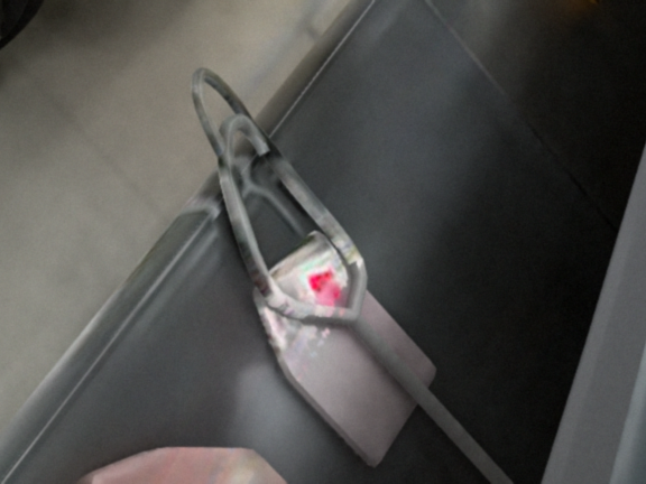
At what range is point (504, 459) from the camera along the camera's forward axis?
1.032 m

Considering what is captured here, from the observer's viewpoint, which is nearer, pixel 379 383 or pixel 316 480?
pixel 316 480

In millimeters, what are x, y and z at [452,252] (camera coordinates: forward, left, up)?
(1100, -115, -9)

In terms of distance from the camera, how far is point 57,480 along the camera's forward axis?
732 millimetres

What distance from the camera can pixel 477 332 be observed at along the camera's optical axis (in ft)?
3.537

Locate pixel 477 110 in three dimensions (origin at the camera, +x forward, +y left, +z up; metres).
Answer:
(1.227, -0.153, 0.131)

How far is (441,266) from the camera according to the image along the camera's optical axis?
108.1 cm

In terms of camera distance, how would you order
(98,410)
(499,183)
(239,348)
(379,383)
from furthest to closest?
(499,183)
(379,383)
(239,348)
(98,410)

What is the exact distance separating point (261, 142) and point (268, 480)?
0.271 meters

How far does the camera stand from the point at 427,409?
962 millimetres

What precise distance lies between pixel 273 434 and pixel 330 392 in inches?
2.40

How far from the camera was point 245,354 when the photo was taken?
87.7 cm

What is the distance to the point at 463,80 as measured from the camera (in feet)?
4.042

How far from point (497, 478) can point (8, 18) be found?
1.677 ft

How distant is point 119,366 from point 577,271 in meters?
0.585

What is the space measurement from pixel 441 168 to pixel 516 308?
0.146 meters

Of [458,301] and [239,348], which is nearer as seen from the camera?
[239,348]

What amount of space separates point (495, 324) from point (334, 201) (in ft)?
0.653

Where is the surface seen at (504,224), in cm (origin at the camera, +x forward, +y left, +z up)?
(117.7, -17.2, 1.7)

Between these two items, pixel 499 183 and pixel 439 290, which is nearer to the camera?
pixel 439 290

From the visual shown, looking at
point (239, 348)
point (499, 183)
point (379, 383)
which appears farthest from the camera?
point (499, 183)

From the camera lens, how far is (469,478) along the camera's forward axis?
992mm

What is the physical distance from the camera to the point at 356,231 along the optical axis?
1.018 meters
